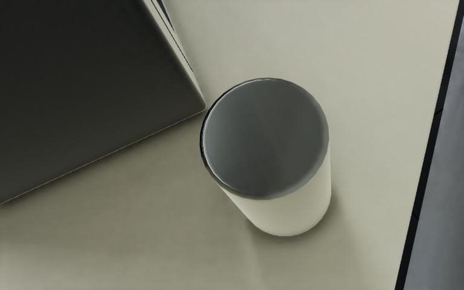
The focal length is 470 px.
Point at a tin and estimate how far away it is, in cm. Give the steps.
Pixel: (246, 143)
Edges: (202, 159), (329, 154)
Span in the image = sqrt((329 - 202)**2 + (159 - 154)**2) = 127 px
Physical span ~ 4.8 cm
Depth = focal length * physical span / span in the image = 470 * 4.8 / 127 = 17.8 cm
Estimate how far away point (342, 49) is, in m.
0.282
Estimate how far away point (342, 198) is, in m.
0.252
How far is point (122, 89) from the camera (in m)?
0.233
